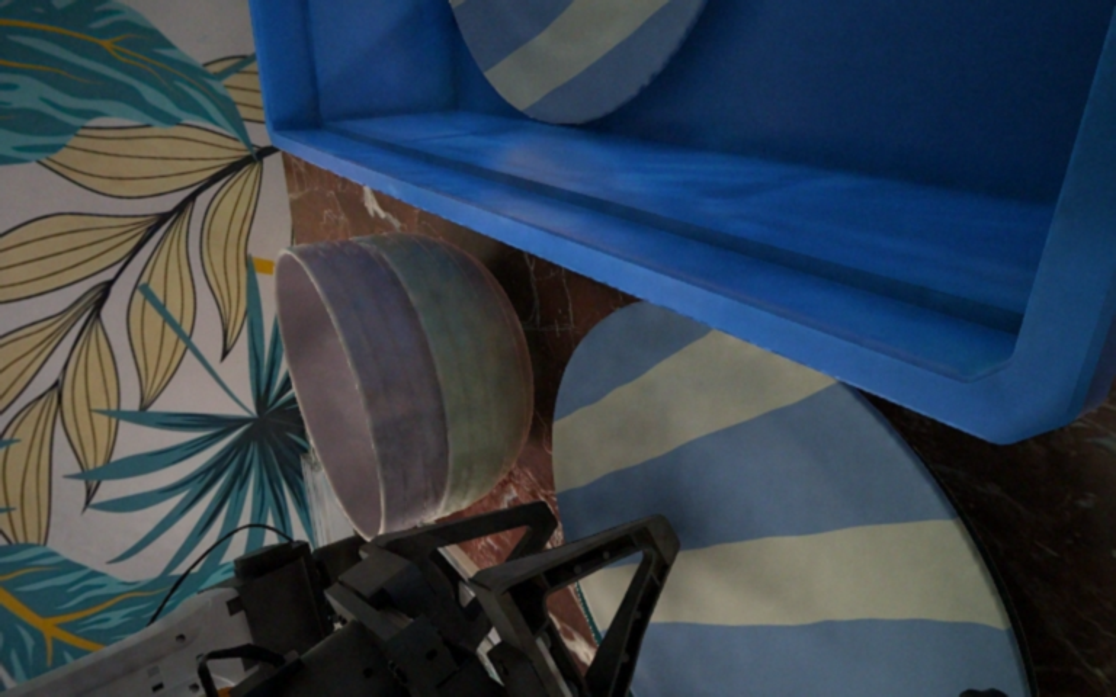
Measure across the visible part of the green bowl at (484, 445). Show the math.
Physical size ~ 13.2 cm
Edges: (424, 234), (490, 492)
Size in pixels = sqrt((490 - 424)**2 + (492 - 234)**2) = 266 px
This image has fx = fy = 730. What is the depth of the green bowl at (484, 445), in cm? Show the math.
Distance = focal length * physical size / size in pixels = 730 * 13.2 / 266 = 36.2 cm
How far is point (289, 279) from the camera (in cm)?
40.0
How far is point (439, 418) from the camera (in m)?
0.326
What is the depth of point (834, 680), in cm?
22.3
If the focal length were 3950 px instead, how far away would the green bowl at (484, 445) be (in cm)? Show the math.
Distance = focal length * physical size / size in pixels = 3950 * 13.2 / 266 = 196.0 cm
